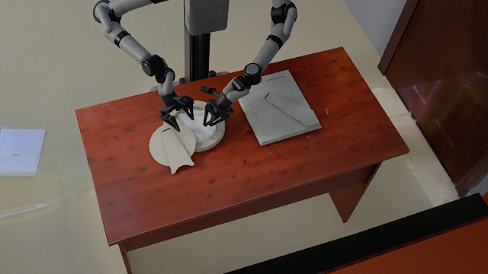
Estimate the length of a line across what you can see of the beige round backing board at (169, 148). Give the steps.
Real size ~ 17.2 cm
Edge pixels: (152, 156), (195, 137)
Size in pixels = sqrt((195 - 152)**2 + (156 - 137)**2) = 47 px
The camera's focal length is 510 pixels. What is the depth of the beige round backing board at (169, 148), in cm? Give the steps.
Depth = focal length * real size / size in pixels = 510 * 17.2 / 47 = 186.6 cm
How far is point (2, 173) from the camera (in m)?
2.626
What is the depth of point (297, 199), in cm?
220.3
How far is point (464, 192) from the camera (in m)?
2.726
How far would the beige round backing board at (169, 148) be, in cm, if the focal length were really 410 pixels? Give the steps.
Depth = focal length * real size / size in pixels = 410 * 17.2 / 47 = 150.0 cm
